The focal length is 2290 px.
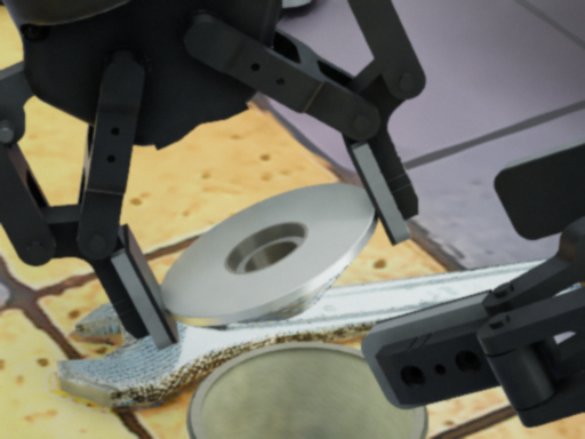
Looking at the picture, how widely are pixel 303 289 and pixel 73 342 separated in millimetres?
198

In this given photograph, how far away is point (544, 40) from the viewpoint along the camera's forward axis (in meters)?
1.06

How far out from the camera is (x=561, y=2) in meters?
1.09

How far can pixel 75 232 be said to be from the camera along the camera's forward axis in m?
0.71

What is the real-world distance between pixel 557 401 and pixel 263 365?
0.587 ft

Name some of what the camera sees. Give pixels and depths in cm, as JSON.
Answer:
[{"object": "silver disc", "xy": [242, 265], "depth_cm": 73.9}]

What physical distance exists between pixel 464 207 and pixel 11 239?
0.29 meters

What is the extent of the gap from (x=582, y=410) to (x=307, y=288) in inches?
7.77

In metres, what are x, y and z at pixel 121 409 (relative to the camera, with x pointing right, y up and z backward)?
(-0.063, -0.070, -0.843)

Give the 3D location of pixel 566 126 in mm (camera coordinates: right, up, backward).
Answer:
(120, 41, -1004)

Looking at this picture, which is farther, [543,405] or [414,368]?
[414,368]

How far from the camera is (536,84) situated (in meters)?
1.03

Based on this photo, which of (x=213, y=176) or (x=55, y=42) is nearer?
(x=55, y=42)

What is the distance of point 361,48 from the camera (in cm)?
105.8

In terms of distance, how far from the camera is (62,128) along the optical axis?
1.00 metres

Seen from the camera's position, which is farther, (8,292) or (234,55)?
(8,292)

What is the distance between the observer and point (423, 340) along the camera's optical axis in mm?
548

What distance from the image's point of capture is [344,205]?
2.413 ft
